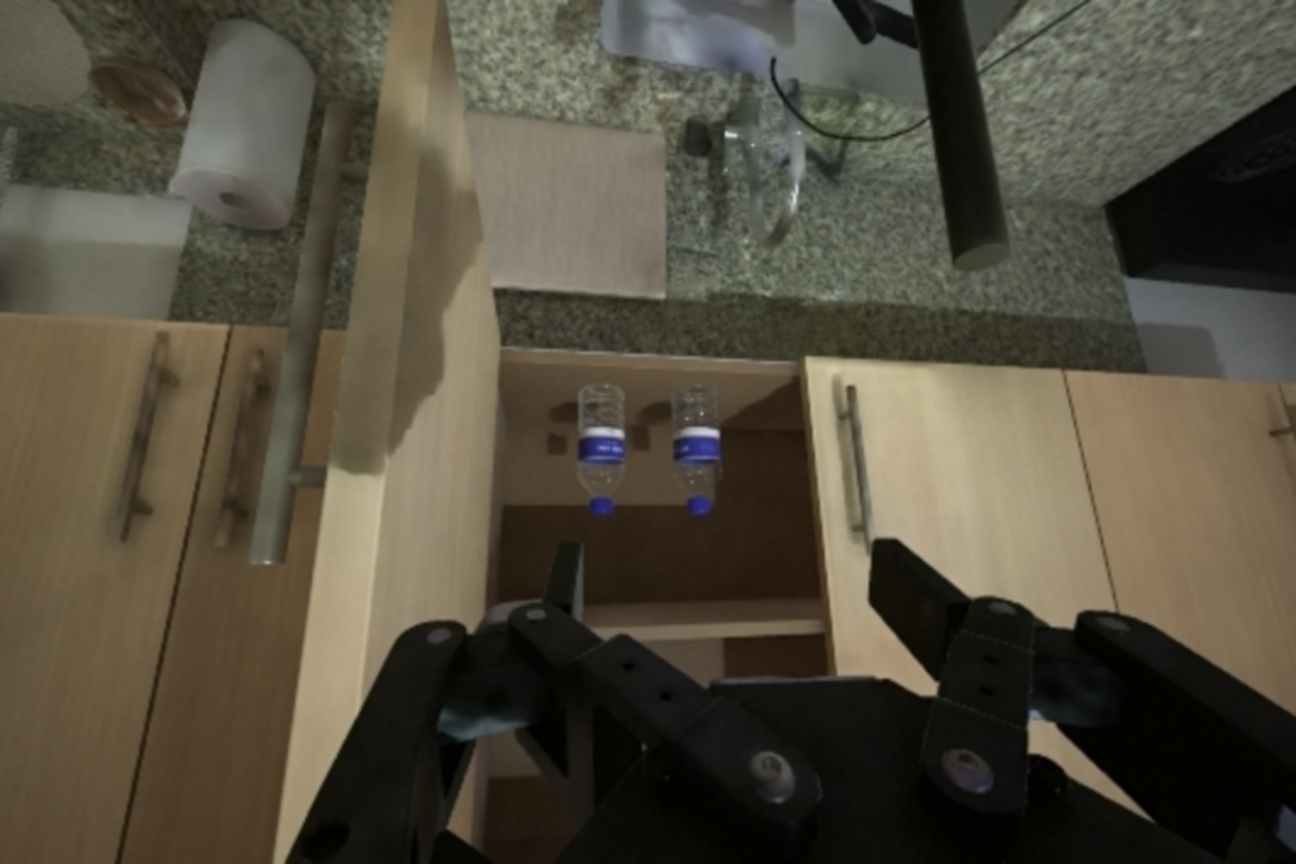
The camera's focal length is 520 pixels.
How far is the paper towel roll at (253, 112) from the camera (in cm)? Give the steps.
Real size ≈ 31.7 cm
Endpoints: (227, 221), (274, 31)
Size in pixels = √((274 - 227)² + (221 - 31)²) = 196 px
Distance = focal length × real size / size in pixels = 520 × 31.7 / 196 = 84.1 cm
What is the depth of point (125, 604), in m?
0.50
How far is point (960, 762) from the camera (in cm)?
6.7
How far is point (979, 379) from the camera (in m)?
0.74
